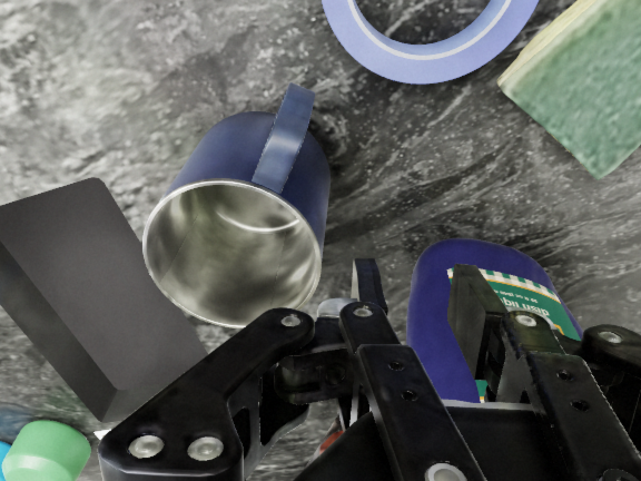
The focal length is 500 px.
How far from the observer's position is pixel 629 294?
13.94 inches

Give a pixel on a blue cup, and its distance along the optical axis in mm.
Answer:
(239,175), 222 mm

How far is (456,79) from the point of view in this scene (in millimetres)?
281

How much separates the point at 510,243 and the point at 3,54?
33.7cm

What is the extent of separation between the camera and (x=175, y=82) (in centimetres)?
29.1

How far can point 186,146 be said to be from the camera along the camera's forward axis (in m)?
0.31

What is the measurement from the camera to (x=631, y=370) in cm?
11.4

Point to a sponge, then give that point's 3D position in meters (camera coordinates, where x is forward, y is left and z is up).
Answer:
[637,60], at (0.255, -0.160, 0.091)

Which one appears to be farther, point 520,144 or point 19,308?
point 19,308

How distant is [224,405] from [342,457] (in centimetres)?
2.3

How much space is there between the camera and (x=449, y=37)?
26.9 cm

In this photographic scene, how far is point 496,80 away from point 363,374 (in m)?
0.23

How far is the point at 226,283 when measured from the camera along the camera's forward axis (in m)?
0.29

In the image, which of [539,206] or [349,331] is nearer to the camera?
[349,331]

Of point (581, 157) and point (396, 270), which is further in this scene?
point (396, 270)

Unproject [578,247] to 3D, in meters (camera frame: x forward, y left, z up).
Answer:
(0.336, -0.172, -0.005)

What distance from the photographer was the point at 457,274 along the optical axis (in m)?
0.17

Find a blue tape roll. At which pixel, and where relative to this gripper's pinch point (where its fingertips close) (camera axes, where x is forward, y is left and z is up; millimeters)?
[437,55], offset (77, -27, 109)

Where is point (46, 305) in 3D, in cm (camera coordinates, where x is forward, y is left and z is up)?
(44.5, 25.0, -5.9)

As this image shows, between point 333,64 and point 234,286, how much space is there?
0.14m
